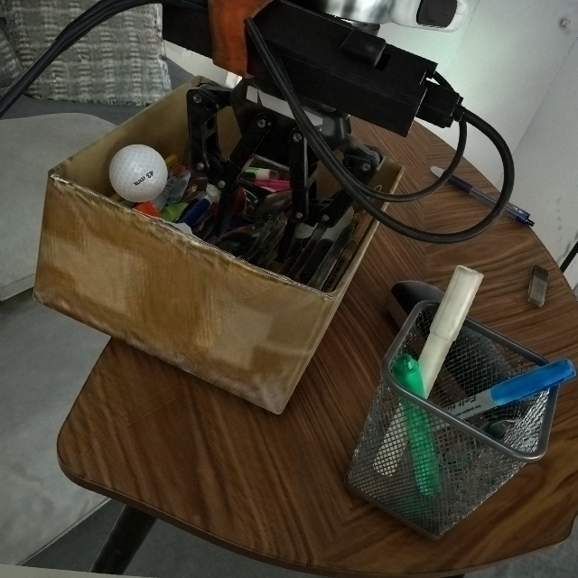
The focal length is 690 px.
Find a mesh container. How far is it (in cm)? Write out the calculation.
Position in the image: (367, 488)
Edge pixels: (402, 521), (501, 334)
Size in the image = sqrt((501 - 402)^2 + (521 - 334)^2) = 212 px
True size ≈ 13.6 cm
Distance = focal length * true size / size in the image = 690 * 13.6 / 212 = 44.3 cm
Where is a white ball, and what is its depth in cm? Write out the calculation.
Position in the image: (128, 172)
Edge pixels: (109, 173), (167, 173)
Size in the image = 167 - 109 = 58 px
True size ≈ 4.2 cm
Distance = focal length * true size / size in the image = 690 * 4.2 / 58 = 50.0 cm
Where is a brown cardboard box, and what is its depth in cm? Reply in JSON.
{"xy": [97, 260], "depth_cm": 45.4}
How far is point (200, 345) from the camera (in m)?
0.46
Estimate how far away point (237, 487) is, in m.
0.42
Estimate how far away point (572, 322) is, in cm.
68.8
